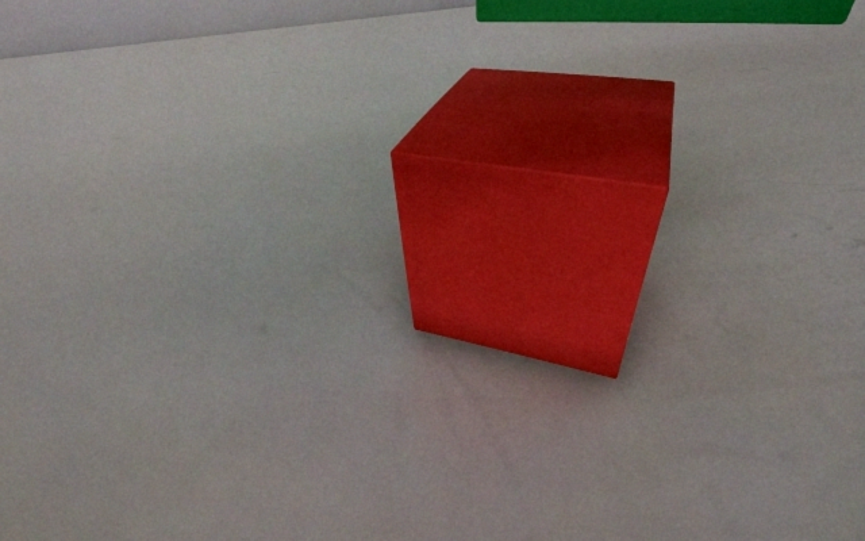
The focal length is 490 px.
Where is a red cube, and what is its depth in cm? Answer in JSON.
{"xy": [506, 213], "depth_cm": 9.3}
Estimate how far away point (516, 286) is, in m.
0.10
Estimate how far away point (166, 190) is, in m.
0.19
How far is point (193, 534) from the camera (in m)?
0.09
